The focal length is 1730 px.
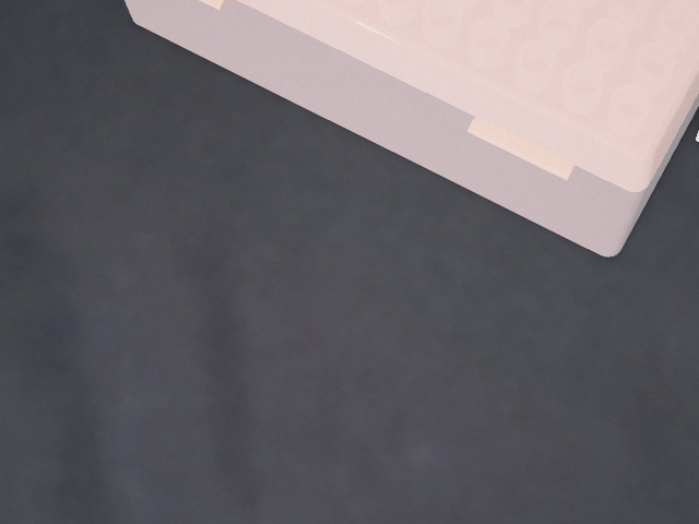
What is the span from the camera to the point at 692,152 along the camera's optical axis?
1.127 ft

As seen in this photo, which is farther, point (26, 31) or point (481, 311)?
point (26, 31)

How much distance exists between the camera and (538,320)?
1.096 ft

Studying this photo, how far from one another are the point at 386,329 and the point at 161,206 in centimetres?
5.2

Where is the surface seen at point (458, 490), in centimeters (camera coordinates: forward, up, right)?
(32.4, -4.3, 2.0)

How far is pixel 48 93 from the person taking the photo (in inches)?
13.98

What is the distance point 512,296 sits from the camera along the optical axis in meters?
0.336

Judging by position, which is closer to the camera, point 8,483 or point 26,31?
point 8,483

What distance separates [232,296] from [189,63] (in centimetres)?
5.1

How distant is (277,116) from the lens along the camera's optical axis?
351mm

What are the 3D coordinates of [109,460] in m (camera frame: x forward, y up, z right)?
(0.330, -0.038, -0.046)

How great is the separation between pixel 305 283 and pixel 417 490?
47 millimetres

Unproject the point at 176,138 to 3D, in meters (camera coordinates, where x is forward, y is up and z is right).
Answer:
(0.350, 0.025, -0.035)

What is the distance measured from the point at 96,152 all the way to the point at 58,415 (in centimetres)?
5.5

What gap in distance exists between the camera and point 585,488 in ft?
1.060

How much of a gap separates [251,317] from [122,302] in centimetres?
2.6

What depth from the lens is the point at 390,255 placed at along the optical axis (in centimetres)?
34.0

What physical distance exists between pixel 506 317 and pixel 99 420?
0.081 meters

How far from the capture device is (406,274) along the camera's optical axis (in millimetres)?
338

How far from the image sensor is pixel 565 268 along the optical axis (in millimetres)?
337
